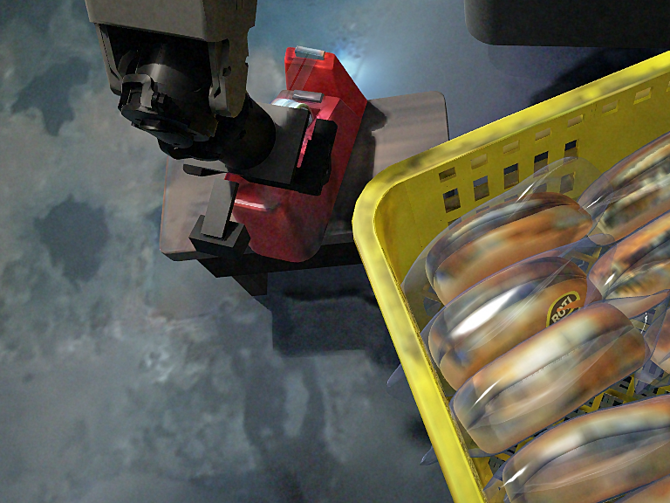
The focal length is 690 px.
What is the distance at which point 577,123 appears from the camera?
51.9 centimetres

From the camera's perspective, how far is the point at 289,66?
2.305 ft

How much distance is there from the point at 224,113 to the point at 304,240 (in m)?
0.233

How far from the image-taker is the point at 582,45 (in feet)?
2.976

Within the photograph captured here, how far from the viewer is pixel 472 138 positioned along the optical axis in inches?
19.68

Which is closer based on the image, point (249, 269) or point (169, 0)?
point (169, 0)

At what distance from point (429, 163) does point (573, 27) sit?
49.9cm

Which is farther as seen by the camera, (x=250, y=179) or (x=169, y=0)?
(x=250, y=179)

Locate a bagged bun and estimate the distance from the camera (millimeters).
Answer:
(564, 374), 472 millimeters

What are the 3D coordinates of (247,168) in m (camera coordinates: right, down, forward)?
(-0.075, -0.070, 0.585)

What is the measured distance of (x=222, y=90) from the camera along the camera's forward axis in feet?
1.476

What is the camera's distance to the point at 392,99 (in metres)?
0.759

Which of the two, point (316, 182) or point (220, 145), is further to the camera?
point (316, 182)

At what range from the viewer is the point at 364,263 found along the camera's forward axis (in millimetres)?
482

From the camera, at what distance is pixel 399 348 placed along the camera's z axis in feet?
1.486

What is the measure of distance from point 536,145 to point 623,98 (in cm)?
6.8

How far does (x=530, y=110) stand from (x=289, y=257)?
295 mm

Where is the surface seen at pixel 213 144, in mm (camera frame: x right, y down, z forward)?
(-93, -81, 524)
